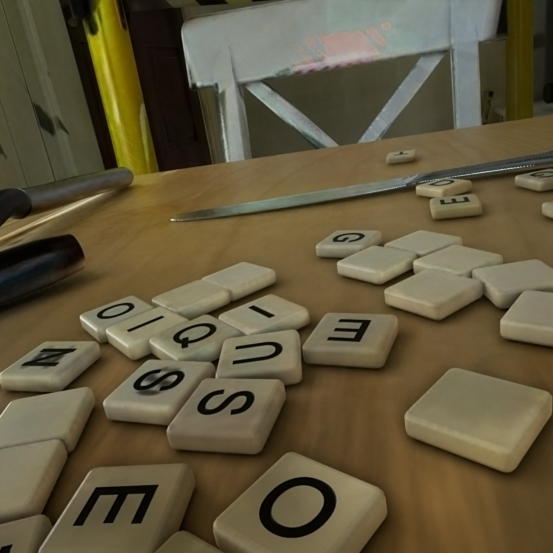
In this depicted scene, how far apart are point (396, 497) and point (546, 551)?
2.1 cm

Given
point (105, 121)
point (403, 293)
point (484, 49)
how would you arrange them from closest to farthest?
point (403, 293) → point (105, 121) → point (484, 49)

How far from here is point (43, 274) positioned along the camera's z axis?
0.202m

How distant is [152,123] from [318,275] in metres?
1.443

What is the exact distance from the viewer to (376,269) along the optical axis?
15.9cm

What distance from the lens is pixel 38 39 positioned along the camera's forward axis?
99.1cm

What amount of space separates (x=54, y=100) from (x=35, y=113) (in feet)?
0.161

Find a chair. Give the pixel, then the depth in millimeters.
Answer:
[342, 26], 723 millimeters

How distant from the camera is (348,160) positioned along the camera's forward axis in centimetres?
39.3

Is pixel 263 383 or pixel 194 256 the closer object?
pixel 263 383

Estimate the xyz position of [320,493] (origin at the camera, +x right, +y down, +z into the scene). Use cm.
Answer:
(0.6, 3.2, 7.8)

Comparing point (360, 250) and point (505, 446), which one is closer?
point (505, 446)

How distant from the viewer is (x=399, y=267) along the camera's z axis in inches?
6.41

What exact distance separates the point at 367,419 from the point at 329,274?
82 mm

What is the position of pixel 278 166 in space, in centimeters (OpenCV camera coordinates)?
(0.2, -8.9, 42.7)

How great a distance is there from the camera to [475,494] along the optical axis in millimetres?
79

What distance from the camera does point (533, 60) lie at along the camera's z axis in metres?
1.769

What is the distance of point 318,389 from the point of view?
0.371 ft
